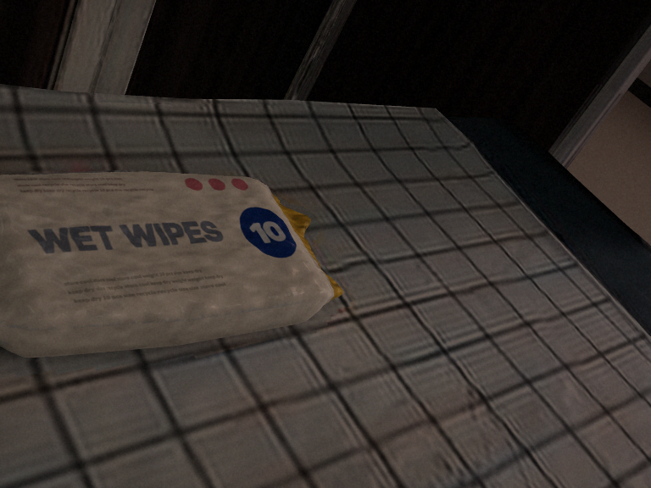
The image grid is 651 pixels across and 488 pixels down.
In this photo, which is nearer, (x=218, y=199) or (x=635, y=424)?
(x=218, y=199)

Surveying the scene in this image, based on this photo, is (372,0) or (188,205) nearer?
(188,205)

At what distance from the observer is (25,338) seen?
0.32 metres

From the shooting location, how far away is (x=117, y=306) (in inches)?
13.13

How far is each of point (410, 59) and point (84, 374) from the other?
772 millimetres

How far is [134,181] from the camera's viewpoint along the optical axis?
0.41 m

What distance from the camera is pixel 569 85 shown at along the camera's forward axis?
1128mm

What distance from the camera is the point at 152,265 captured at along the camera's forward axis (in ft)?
1.19

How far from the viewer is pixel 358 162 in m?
0.60

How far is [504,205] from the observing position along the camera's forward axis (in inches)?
26.12

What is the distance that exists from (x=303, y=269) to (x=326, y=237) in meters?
0.09

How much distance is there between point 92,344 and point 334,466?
0.416ft

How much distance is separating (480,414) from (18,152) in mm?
303

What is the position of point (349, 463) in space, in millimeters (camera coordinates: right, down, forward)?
(12, 106, 364)

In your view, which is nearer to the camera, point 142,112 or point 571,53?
point 142,112

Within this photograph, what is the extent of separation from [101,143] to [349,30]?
55.9 centimetres

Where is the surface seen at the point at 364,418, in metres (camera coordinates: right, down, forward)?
(0.020, 0.091, 0.390)

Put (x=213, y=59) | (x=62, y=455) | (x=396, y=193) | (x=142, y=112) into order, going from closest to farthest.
1. (x=62, y=455)
2. (x=142, y=112)
3. (x=396, y=193)
4. (x=213, y=59)

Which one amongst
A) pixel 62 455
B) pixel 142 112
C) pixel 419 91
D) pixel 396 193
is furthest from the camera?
pixel 419 91

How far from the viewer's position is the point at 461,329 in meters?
0.49

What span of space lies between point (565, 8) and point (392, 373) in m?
0.78

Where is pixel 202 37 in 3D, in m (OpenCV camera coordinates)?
(-0.107, -0.178, 0.648)

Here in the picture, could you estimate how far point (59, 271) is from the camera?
33.5 cm
